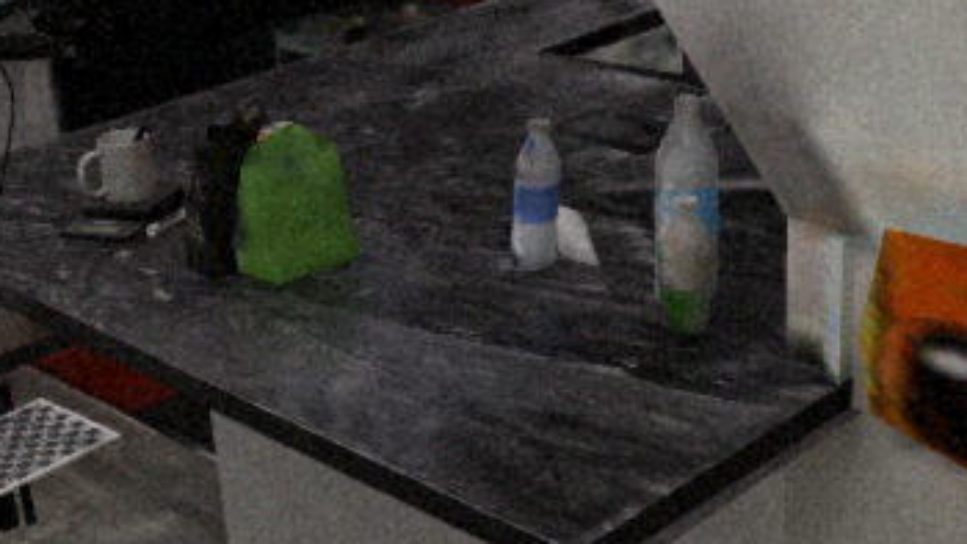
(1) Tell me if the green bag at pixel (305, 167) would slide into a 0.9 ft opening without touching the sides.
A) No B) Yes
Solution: B
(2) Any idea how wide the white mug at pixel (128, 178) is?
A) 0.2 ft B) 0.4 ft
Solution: B
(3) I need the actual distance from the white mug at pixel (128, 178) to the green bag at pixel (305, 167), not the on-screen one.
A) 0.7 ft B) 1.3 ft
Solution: B
